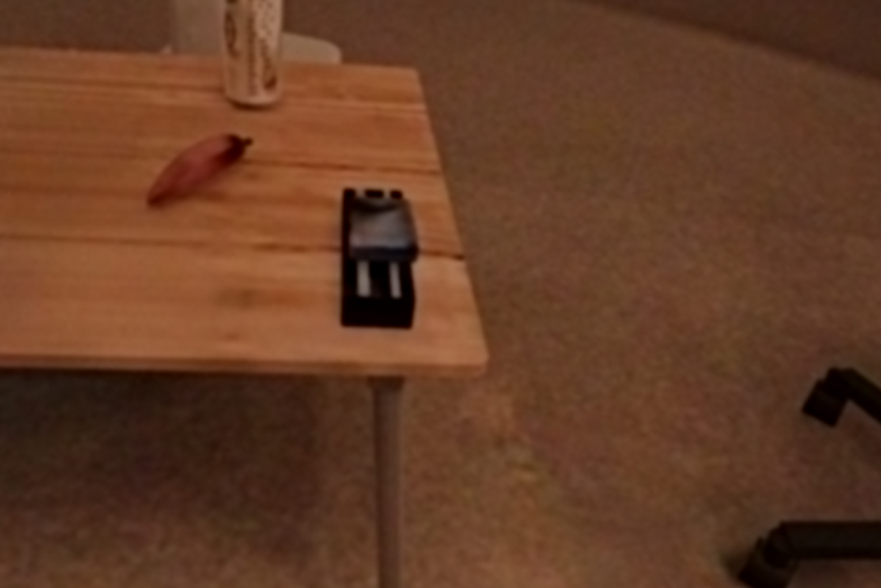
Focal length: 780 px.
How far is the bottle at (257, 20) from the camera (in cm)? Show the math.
Actual span ~ 6.3 cm
Opposite edges: (224, 20), (281, 20)
Span in the image = 281 - 224 = 57 px
Depth = focal length * actual span / span in the image = 780 * 6.3 / 57 = 86.2 cm
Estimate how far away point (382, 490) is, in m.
0.656
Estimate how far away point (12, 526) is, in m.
0.933
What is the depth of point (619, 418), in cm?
117.2
